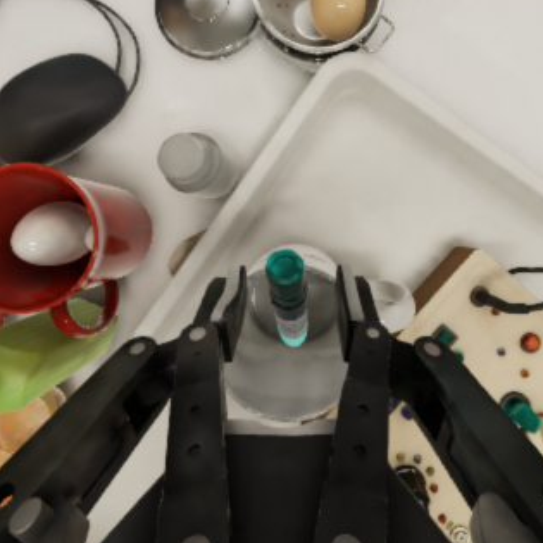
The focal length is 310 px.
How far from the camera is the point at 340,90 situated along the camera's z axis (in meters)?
0.22

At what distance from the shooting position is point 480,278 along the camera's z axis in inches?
8.63

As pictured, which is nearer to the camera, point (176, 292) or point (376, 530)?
point (376, 530)

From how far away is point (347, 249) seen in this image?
0.26 meters

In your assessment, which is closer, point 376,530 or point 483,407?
point 376,530

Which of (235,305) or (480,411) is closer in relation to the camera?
(480,411)

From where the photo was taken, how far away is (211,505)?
7.3 cm

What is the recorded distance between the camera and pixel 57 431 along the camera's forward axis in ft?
0.31

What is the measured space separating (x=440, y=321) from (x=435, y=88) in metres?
0.19

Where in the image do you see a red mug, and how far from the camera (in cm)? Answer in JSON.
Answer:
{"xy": [126, 223], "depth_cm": 23.3}

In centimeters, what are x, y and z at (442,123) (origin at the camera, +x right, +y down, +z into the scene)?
(12.9, -11.2, 20.2)

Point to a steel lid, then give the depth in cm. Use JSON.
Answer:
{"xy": [193, 21], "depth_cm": 22.6}

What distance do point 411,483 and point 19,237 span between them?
306mm

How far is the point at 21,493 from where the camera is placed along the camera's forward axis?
0.280 ft

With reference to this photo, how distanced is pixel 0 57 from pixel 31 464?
13.28 inches

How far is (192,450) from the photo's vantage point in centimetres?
8.4

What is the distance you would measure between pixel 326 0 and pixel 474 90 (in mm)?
145

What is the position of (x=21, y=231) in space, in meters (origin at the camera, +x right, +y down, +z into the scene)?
(-0.158, -0.032, 0.220)

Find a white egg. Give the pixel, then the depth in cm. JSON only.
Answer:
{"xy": [47, 224], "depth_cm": 22.4}

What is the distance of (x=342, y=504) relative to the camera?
7.0 cm
